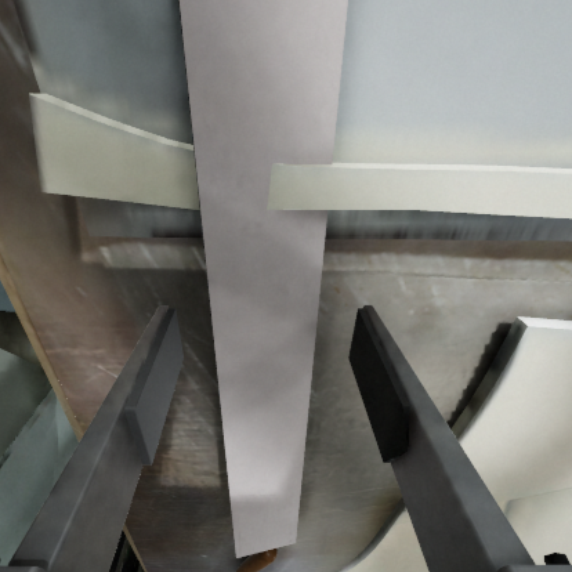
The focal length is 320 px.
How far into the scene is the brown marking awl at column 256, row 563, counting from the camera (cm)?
About 29.8 cm from the camera.
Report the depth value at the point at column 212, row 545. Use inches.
Roughly 12.1 in.
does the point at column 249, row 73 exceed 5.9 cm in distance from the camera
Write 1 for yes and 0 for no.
1
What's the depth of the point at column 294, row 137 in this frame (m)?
0.106 m from the camera.
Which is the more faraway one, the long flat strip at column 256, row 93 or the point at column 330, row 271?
That's the point at column 330, row 271.
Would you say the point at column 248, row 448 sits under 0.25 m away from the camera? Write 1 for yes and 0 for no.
1
